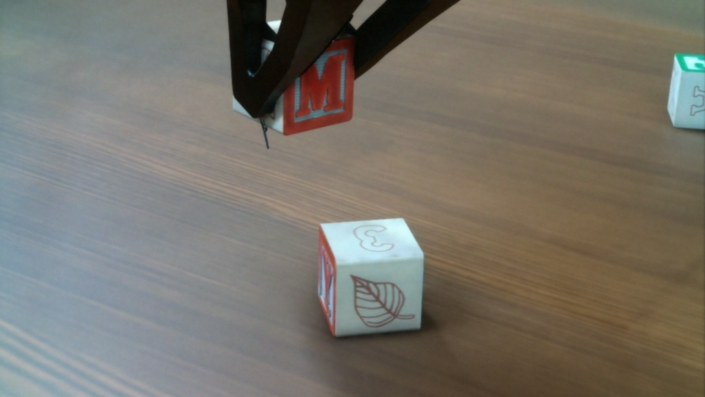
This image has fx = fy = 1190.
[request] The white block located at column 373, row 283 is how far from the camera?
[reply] 39.5 centimeters, roughly.
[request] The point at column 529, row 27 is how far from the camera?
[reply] 75.3 centimeters, roughly.
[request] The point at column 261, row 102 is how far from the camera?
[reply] 39.2 centimeters, roughly.
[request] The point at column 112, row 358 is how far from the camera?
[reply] 38.7 centimeters, roughly.
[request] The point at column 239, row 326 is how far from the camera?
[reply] 40.7 centimeters, roughly.
